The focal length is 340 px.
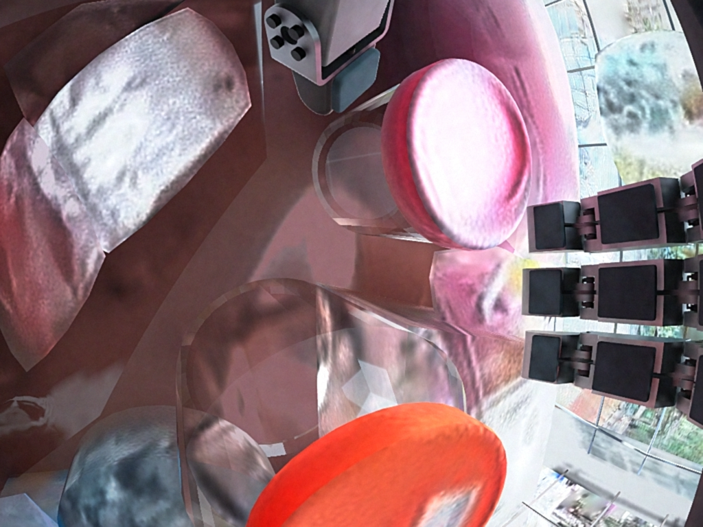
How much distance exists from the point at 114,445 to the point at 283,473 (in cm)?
11.7

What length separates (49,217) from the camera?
0.398 ft

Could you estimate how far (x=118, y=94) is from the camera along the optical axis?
13.0 centimetres

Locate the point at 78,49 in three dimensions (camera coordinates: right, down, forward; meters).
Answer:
(-0.147, -0.115, 0.117)

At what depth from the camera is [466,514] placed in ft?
0.30

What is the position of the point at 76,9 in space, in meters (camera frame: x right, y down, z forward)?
(-0.155, -0.143, 0.109)

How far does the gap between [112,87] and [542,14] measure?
0.26m

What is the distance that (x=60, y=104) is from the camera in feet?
0.38

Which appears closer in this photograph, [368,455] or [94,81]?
[368,455]

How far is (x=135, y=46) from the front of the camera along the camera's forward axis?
12.9 centimetres

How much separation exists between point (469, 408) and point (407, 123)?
13.2 centimetres

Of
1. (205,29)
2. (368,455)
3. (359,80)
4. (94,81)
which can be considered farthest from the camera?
(205,29)

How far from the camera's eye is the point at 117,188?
139 millimetres

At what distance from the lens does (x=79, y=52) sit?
0.12 meters

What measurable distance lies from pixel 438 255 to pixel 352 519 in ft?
0.47

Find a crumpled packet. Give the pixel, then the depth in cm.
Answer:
[153,106], 14.1 cm

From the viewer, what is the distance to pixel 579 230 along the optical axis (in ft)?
0.46
